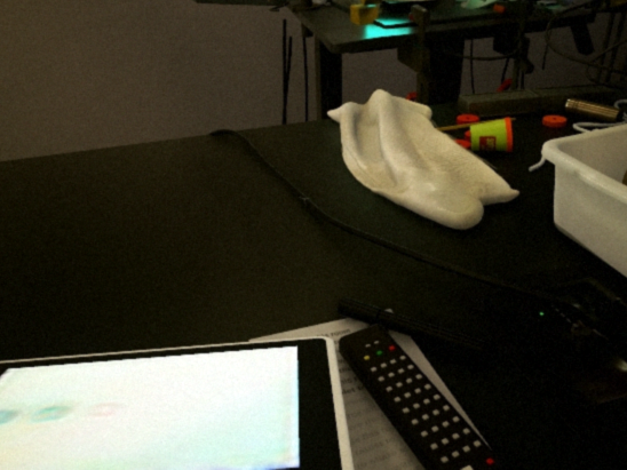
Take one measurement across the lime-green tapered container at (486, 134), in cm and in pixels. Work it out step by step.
Physical span ~ 4.9 cm
Edge pixels: (470, 134), (506, 134)
Apparent span = 506 - 470 = 36 px
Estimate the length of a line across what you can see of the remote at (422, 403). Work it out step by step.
Physical span ~ 4.3 cm
Edge pixels: (394, 428), (438, 389)
Apparent span = sqrt((438 - 394)**2 + (428 - 389)**2) = 59 px
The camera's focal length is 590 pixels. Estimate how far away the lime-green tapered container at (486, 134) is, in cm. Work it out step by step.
Depth = focal length * physical span / apparent span = 590 * 4.9 / 36 = 80.3 cm
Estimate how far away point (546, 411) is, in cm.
43.6
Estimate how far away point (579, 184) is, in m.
0.60
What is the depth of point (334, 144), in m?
0.92
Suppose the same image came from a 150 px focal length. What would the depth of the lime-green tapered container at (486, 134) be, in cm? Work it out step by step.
Depth = focal length * physical span / apparent span = 150 * 4.9 / 36 = 20.4 cm
